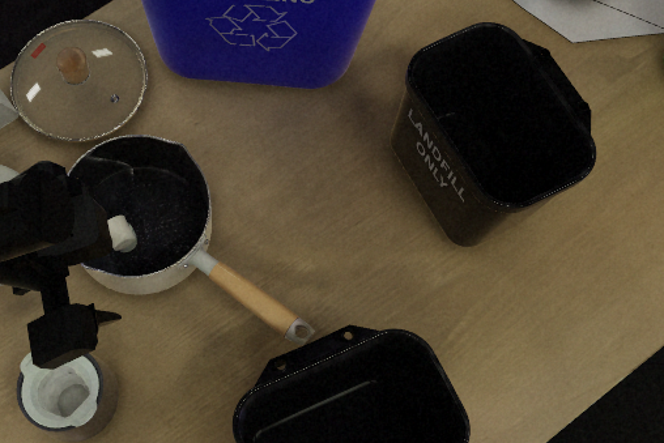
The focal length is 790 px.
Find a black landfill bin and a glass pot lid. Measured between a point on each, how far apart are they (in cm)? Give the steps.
Black landfill bin: pixel (471, 99), depth ≈ 92.3 cm
Glass pot lid: pixel (109, 88), depth ≈ 95.5 cm
Gap in the image plane ≈ 42.6 cm
Depth gap = 95.5 - 92.3 = 3.2 cm
Straight-line distance = √(gap in the image plane² + depth gap²) = √(42.6² + 3.2²) = 42.7 cm
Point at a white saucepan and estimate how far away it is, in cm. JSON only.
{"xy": [139, 171], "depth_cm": 93.9}
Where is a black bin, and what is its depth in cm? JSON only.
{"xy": [313, 412], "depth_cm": 84.4}
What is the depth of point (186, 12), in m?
0.820
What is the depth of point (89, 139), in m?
0.945
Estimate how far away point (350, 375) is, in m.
0.845
